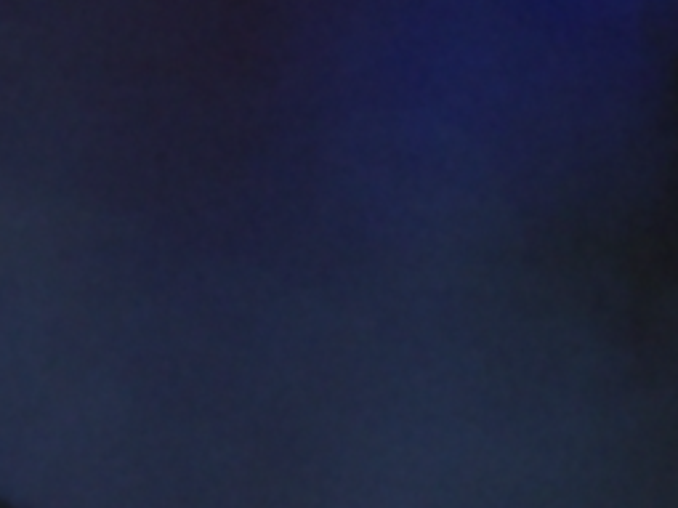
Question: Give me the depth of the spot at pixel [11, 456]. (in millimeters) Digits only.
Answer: 158

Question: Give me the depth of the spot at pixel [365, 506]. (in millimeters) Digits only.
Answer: 183

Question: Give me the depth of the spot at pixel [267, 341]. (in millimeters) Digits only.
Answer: 168

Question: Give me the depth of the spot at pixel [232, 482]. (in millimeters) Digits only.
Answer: 173

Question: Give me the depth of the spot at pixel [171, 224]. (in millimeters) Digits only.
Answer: 158

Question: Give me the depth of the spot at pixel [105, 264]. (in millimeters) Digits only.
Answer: 156

